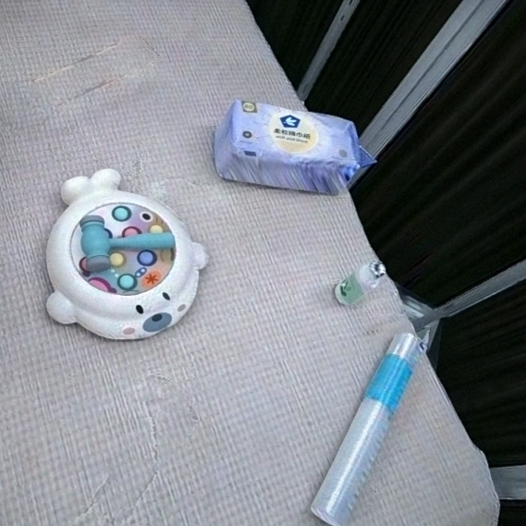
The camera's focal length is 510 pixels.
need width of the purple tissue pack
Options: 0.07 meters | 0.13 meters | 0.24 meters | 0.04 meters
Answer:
0.13 meters
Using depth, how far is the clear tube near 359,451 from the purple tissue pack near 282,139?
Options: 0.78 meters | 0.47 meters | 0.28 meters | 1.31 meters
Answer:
0.47 meters
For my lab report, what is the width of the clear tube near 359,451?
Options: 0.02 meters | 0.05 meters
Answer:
0.05 meters
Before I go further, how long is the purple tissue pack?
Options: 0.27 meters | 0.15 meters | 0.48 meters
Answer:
0.27 meters
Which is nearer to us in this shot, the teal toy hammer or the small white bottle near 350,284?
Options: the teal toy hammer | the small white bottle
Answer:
the teal toy hammer
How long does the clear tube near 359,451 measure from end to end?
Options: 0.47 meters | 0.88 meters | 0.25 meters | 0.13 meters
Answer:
0.25 meters
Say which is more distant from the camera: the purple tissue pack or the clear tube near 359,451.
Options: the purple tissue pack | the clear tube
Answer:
the purple tissue pack
